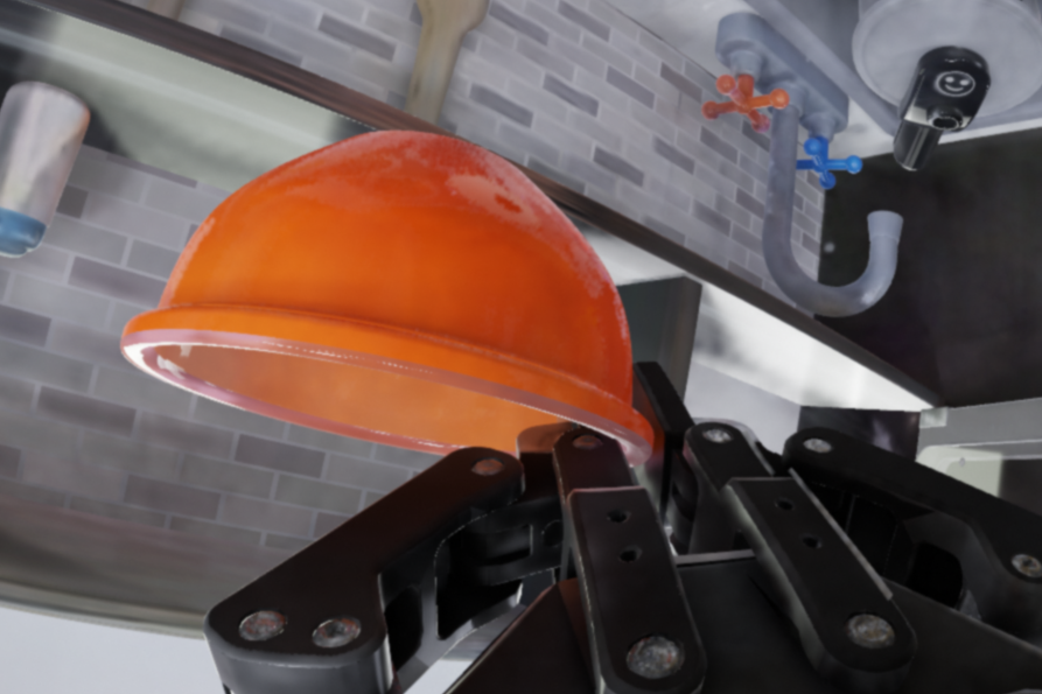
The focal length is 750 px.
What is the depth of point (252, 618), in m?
0.085
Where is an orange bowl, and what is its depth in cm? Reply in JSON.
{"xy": [349, 303], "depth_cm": 10.8}
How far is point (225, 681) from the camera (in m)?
0.084
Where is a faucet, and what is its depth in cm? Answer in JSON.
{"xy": [834, 303], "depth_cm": 40.5}
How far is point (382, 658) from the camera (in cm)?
8.1
